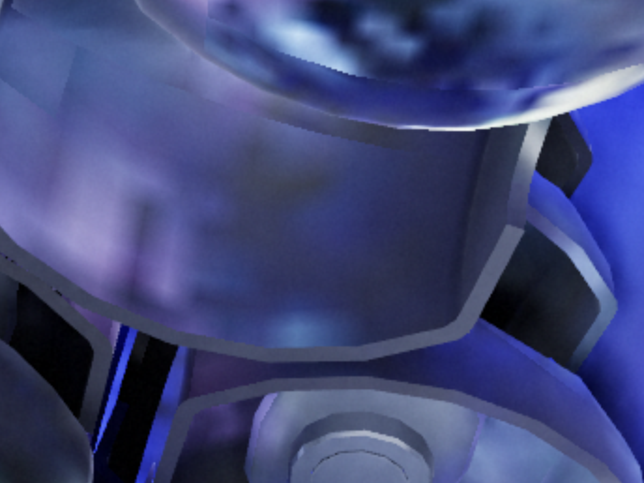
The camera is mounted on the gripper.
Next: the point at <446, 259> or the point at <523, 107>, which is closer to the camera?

point at <523, 107>

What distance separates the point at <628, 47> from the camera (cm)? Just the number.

13.5

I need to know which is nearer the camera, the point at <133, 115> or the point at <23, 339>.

point at <133, 115>

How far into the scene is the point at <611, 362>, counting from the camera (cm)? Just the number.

25.1

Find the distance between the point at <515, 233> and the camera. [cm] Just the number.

17.2

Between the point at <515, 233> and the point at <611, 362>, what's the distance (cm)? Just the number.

8.5

